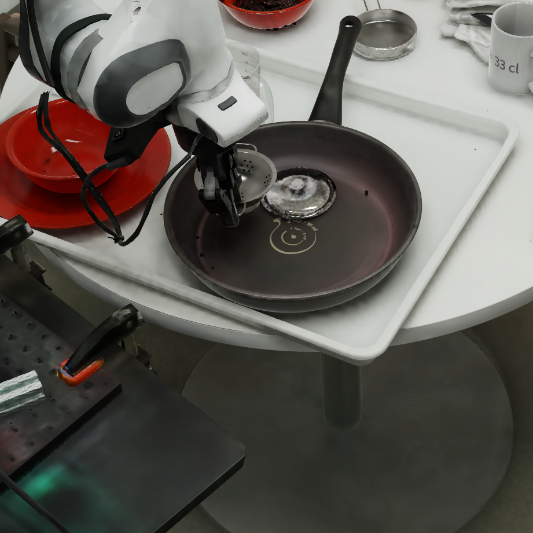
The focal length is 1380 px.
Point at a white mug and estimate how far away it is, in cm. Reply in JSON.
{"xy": [513, 59], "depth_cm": 184.0}
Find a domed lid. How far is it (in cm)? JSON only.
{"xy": [299, 186], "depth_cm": 173.1}
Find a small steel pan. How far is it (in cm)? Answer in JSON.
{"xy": [391, 38], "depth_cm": 198.6}
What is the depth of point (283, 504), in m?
2.26
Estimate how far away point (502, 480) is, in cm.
228.9
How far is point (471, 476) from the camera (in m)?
2.29
